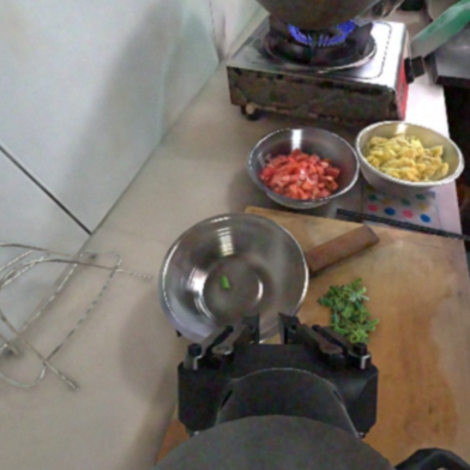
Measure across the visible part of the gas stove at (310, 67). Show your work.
Actual size ≈ 37.3 cm
Edge pixels: (229, 60), (414, 78)
Size in pixels = √((414 − 229)² + (78 − 60)²) = 186 px
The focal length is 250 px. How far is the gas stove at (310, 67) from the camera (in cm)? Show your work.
Depth = focal length × actual size ÷ size in pixels = 250 × 37.3 ÷ 186 = 50.1 cm
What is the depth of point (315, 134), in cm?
46.6
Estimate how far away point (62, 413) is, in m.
0.294
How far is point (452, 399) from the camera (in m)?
0.264
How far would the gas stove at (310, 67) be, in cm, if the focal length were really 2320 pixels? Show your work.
Depth = focal length × actual size ÷ size in pixels = 2320 × 37.3 ÷ 186 = 465.2 cm
